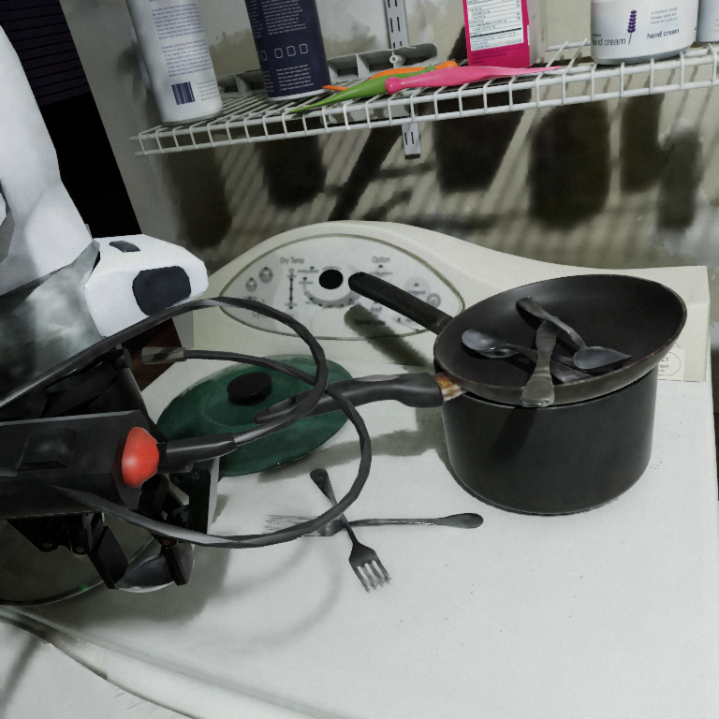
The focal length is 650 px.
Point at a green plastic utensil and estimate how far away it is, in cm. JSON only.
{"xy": [365, 90], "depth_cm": 70.8}
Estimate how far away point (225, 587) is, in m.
0.545
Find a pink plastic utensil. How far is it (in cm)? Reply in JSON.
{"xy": [465, 74], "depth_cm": 67.0}
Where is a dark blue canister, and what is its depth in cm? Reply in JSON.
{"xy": [304, 62], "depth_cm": 77.5}
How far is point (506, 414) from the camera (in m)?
0.497
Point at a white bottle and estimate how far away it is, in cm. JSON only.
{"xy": [184, 88], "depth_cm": 77.2}
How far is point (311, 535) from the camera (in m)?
0.577
